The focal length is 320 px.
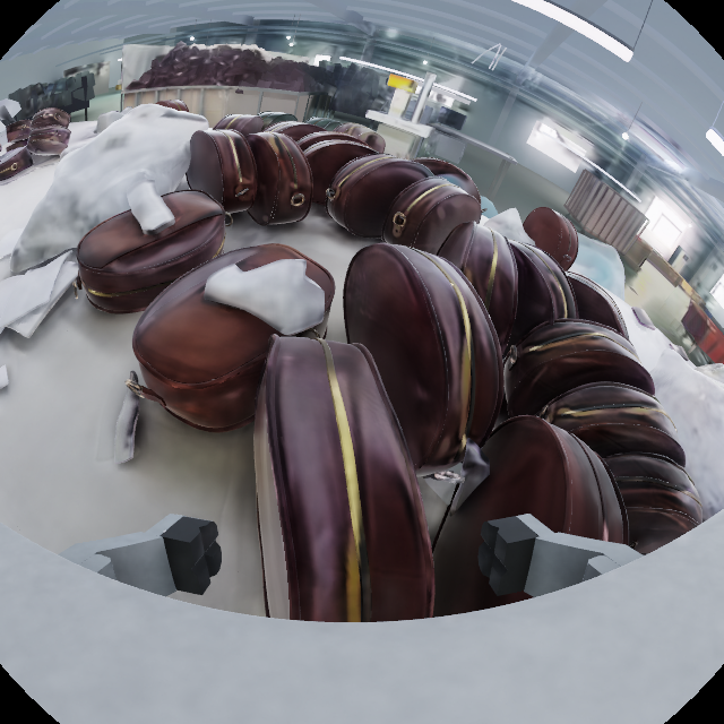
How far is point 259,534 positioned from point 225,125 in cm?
76.9

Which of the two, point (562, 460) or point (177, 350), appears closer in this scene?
point (562, 460)

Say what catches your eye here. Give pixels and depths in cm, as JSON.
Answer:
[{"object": "brown pouch", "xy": [189, 231], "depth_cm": 36.1}]

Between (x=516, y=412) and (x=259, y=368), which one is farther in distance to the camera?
(x=516, y=412)

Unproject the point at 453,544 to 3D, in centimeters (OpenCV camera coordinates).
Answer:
(7.3, 14.7, 22.7)

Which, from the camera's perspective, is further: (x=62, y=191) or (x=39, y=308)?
(x=62, y=191)

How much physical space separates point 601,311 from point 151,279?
629 mm

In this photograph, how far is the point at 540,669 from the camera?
2.0 cm

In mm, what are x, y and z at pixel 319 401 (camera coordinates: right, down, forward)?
(-20, 18, 151)

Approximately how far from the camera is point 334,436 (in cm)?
14.2

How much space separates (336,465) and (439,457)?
0.119m

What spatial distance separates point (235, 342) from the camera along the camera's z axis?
25.1 cm

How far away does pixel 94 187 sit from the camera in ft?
1.132

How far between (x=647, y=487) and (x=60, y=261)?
0.765 metres

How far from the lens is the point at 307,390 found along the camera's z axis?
154mm

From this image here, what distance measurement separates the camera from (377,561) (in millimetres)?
128

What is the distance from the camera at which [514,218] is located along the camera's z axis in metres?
0.795

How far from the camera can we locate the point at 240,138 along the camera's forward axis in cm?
44.4
